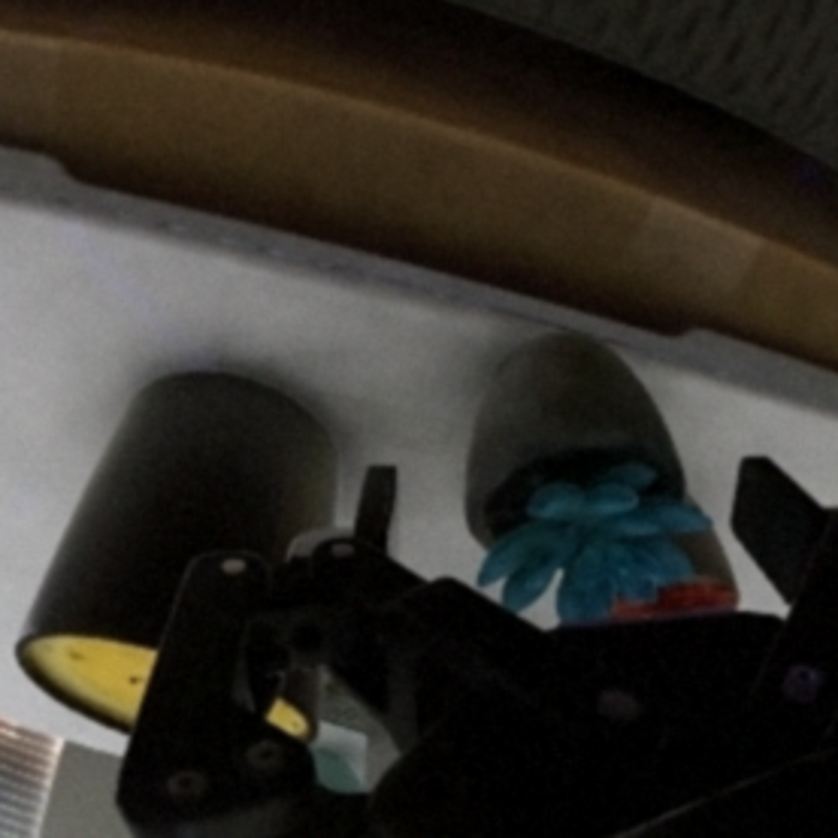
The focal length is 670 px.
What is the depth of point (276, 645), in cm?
10.6
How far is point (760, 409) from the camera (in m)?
0.225
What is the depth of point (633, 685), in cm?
7.2
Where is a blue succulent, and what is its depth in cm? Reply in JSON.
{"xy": [600, 437], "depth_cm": 15.9}
